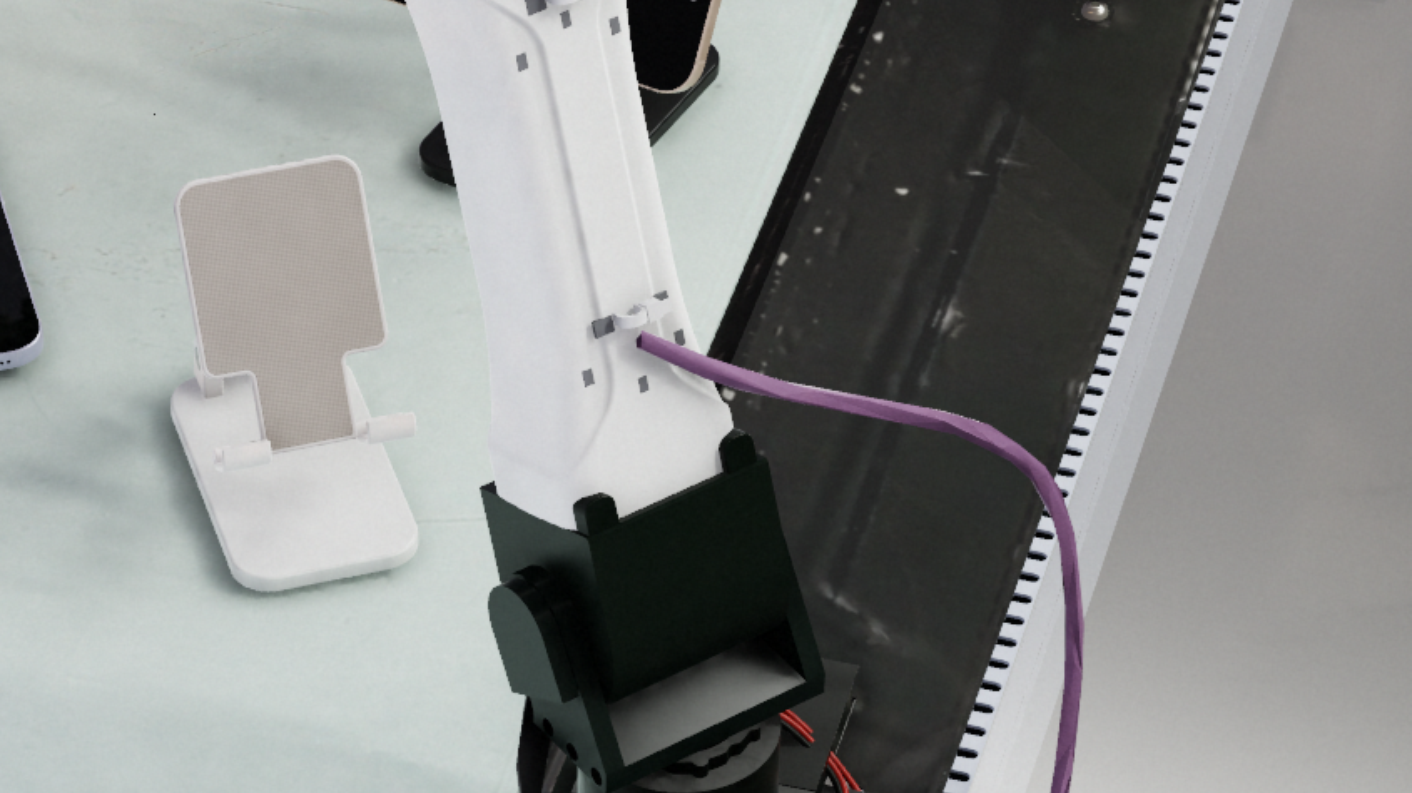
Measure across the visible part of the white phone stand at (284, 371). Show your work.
Actual span ≈ 13.9 cm
Opposite edges: (244, 170), (326, 580)
Apparent span = √((326 - 244)² + (580 - 170)²) = 418 px
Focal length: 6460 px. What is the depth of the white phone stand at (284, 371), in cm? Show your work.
Distance from the camera = focal length · actual span / apparent span = 6460 · 13.9 / 418 = 214.8 cm
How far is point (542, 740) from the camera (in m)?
1.979
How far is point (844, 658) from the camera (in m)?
2.114
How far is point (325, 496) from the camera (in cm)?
217.5
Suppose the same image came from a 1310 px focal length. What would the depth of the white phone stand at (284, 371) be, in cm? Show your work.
Distance from the camera = focal length · actual span / apparent span = 1310 · 13.9 / 418 = 43.6 cm
